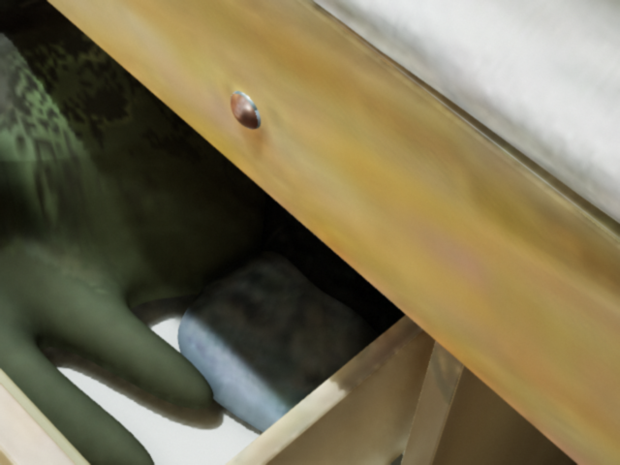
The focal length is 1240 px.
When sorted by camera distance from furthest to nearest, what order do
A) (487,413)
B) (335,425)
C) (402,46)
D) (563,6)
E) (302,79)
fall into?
(487,413) > (335,425) > (302,79) > (402,46) > (563,6)

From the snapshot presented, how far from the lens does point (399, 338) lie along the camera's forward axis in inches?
23.66

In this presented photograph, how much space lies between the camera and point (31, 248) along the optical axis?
2.254ft

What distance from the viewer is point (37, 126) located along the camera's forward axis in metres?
0.637

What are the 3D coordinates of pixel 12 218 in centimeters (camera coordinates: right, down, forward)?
(-16.1, -0.8, 67.1)

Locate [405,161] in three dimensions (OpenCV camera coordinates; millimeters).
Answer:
(31, -23, 398)

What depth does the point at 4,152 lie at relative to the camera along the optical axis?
63.5 cm

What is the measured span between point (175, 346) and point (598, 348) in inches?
16.35

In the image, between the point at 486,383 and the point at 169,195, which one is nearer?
the point at 486,383

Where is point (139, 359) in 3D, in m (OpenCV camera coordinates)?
(-0.095, 0.071, 0.693)

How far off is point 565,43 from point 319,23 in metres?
0.092

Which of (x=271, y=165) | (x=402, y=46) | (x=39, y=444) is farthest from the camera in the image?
(x=39, y=444)

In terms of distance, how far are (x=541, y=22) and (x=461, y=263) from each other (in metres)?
0.100

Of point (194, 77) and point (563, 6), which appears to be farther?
point (194, 77)

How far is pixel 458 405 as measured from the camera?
2.028ft

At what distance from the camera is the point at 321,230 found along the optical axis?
466 millimetres

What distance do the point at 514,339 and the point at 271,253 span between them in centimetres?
34.4

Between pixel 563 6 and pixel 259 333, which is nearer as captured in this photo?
pixel 563 6

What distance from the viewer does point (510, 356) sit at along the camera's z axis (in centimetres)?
41.5

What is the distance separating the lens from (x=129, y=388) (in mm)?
734

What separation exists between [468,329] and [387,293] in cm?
4.0

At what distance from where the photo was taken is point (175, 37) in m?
0.468

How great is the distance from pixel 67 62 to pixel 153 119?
6.1 centimetres
